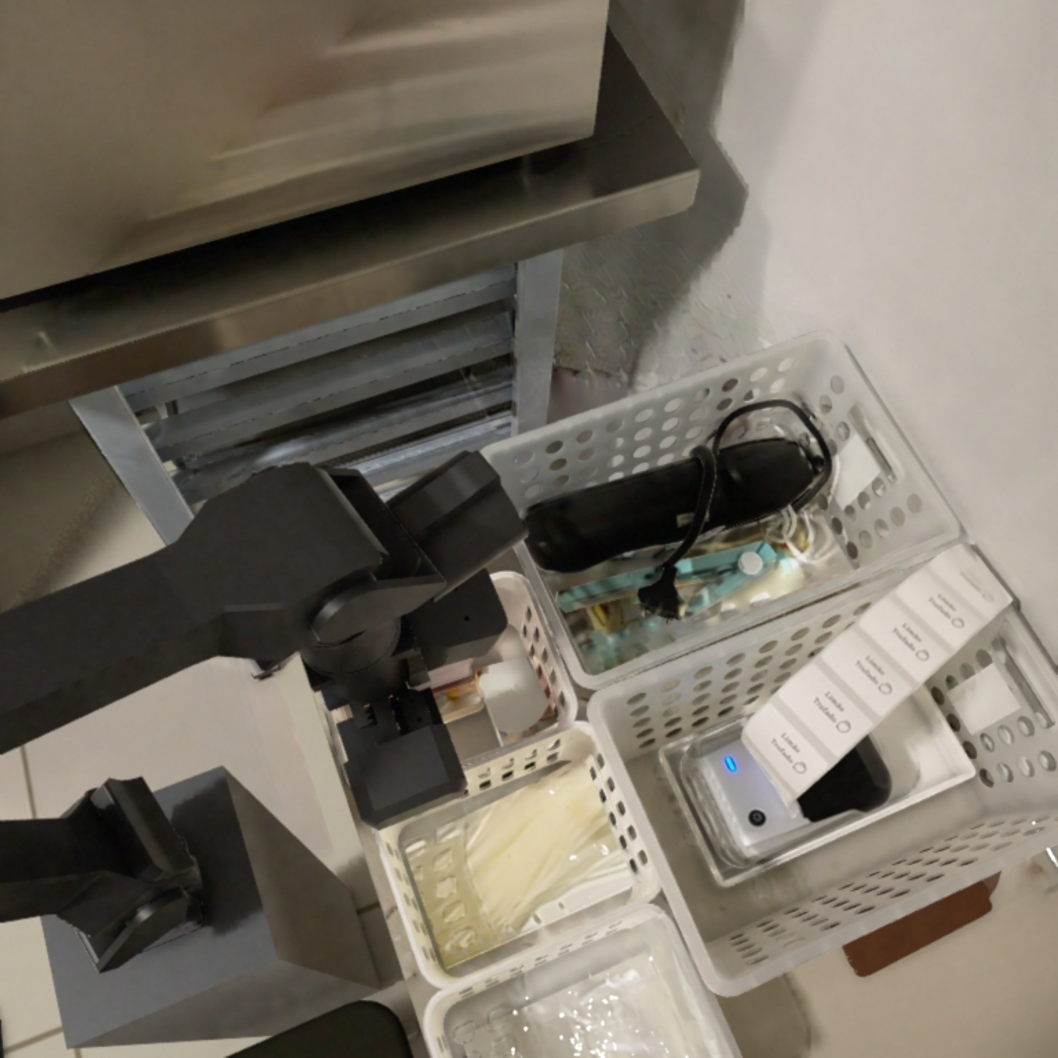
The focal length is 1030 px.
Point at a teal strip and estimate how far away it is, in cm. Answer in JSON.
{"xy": [733, 571], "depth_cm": 76.9}
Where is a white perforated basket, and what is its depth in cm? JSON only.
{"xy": [922, 536], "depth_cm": 73.9}
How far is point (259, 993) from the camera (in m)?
0.82
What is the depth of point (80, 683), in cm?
38.0
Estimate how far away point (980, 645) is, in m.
0.71
